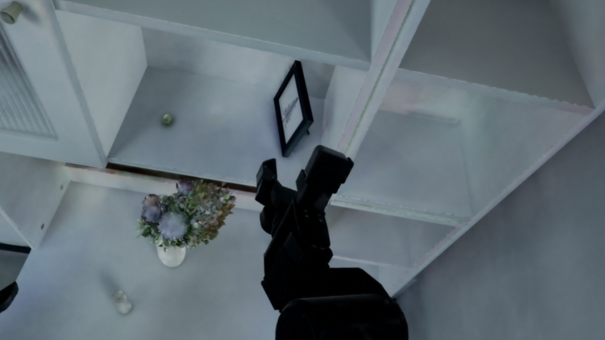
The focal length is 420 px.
Input: Which of these two is further from the camera: pixel (481,68), pixel (128,82)?
Output: pixel (128,82)
Input: Between pixel (167,243) and pixel (283,38), which is nearer the lens?
Output: pixel (283,38)
Input: How far apart, point to point, are pixel (405,77) and pixel (128,82) in centimetres?
Output: 53
Input: If you stretched a string from pixel (456,62) straight to pixel (562,73), how long would it be in centimetres?
Output: 16
Input: Let me know the depth of pixel (405,77). In centimetres, please.
Output: 54
